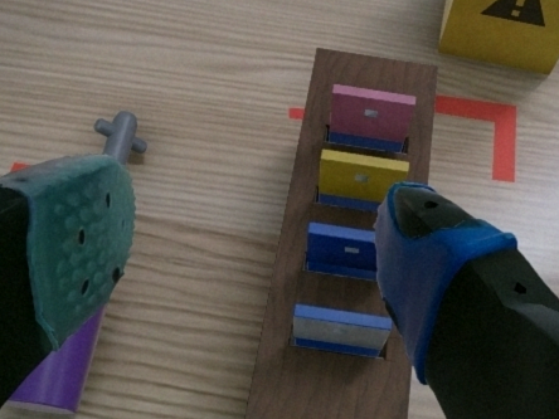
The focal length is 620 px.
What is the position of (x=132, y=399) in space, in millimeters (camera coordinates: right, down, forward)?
(-53, 69, 234)

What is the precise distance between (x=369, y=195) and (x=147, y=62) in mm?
151

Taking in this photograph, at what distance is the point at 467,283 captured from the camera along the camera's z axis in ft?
0.276

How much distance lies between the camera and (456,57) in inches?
11.80

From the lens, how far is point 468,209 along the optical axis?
0.864 feet

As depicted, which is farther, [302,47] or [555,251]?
[302,47]

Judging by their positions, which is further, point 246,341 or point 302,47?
point 302,47

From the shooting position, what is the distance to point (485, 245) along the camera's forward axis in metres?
0.083

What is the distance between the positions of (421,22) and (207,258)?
0.161 metres

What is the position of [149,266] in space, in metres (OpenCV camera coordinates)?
(-0.051, 0.023, 0.256)

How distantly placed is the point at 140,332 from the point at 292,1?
177 millimetres

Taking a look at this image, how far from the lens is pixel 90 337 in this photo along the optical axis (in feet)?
0.749

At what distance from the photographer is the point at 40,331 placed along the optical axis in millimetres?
103

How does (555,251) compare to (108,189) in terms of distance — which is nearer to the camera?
(108,189)

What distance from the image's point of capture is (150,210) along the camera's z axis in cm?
26.7

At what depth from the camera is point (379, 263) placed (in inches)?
4.42

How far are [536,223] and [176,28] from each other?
19.1 centimetres
